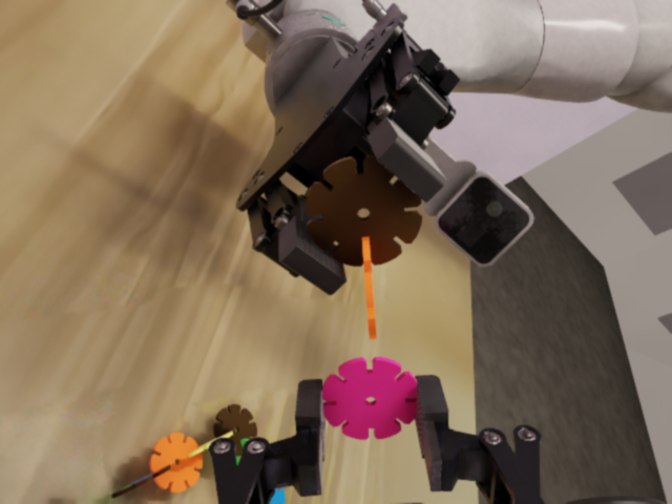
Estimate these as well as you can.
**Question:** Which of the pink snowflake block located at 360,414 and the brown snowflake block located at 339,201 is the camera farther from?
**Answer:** Farther: the pink snowflake block

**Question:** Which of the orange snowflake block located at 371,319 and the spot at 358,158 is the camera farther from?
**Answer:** Farther: the spot at 358,158

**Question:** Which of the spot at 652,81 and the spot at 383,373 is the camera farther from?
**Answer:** Farther: the spot at 652,81

